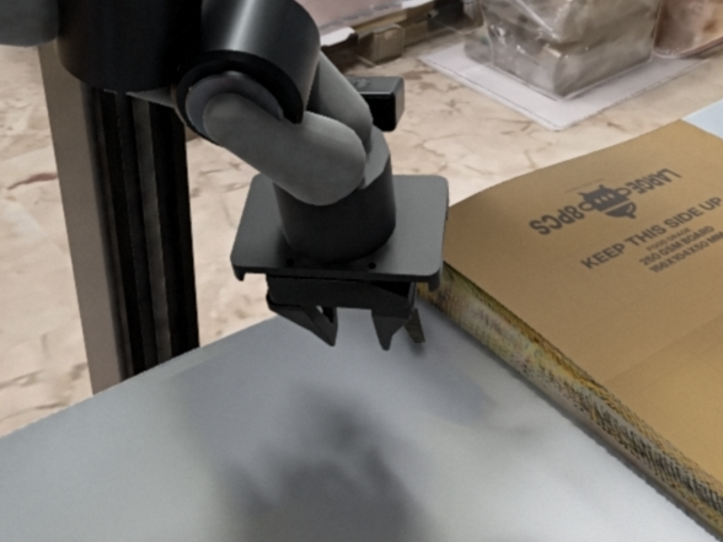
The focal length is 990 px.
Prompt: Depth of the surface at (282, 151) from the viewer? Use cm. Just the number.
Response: 41.5

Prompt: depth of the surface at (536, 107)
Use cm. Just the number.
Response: 243.4

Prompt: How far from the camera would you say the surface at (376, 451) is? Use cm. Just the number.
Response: 60.0

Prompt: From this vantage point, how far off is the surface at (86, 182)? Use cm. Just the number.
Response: 91.0

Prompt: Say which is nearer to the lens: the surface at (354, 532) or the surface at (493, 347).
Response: surface at (354, 532)

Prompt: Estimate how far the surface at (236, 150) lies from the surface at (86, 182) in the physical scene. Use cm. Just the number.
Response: 54.4

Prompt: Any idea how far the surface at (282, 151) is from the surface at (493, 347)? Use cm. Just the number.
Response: 29.7

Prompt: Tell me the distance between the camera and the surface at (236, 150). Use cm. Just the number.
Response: 40.9

